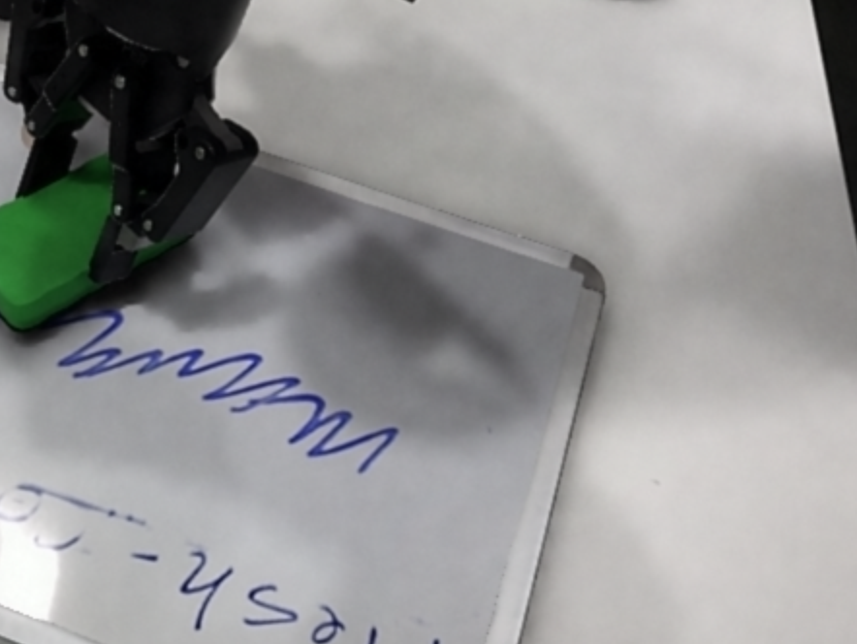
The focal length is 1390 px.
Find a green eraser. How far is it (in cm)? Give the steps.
Pixel: (26, 266)
Edges: (26, 198), (79, 301)
Apparent span = sqrt((79 - 26)**2 + (301 - 198)**2) = 116 px
Real span ~ 5.6 cm
Distance from the camera = focal length * real span / apparent span = 1390 * 5.6 / 116 = 67.1 cm
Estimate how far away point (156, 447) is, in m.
0.589
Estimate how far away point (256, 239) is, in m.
0.676
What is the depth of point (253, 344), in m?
0.631
